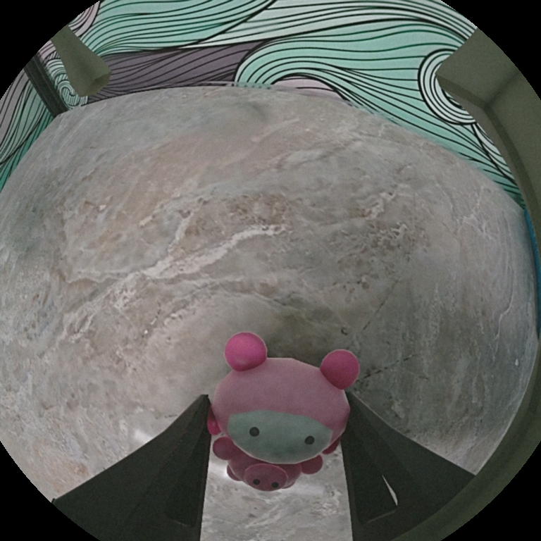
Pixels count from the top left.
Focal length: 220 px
Pixel (327, 330) sits 5 inches from the camera.
Relative to the camera, pixel (227, 325) sits at a depth of 5 inches.
The distance between the lens and pixel (354, 65) is 6 inches.
